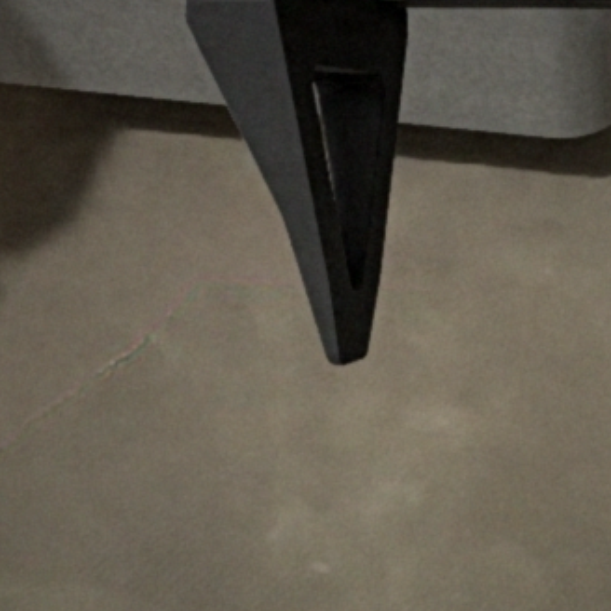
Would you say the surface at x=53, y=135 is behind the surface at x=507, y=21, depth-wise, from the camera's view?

yes

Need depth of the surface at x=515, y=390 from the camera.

87.5 centimetres

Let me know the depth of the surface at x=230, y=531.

86.0 centimetres

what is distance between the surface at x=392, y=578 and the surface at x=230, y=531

10.5 centimetres

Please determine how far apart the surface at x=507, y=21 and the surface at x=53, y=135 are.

38.7 centimetres

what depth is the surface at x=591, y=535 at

81.6 centimetres

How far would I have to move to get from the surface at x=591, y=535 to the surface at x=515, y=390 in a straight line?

10.7 centimetres

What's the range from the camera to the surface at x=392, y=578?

82.5 centimetres

